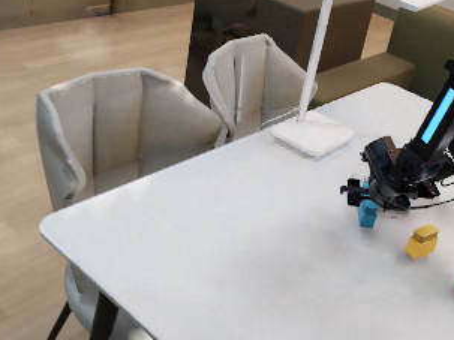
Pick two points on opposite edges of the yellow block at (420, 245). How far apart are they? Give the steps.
Actual size ≈ 7.7 cm
Edges: (416, 259), (428, 224)
Size in the image = √((428 − 416)² + (259 − 224)²) = 37 px
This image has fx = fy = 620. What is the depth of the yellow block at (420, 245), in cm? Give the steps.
Depth = focal length × actual size ÷ size in the image = 620 × 7.7 ÷ 37 = 129.0 cm
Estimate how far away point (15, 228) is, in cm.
230.8
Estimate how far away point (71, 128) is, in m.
1.527
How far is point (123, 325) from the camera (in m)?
1.395
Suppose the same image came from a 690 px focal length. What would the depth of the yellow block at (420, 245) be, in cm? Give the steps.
Depth = focal length × actual size ÷ size in the image = 690 × 7.7 ÷ 37 = 143.6 cm
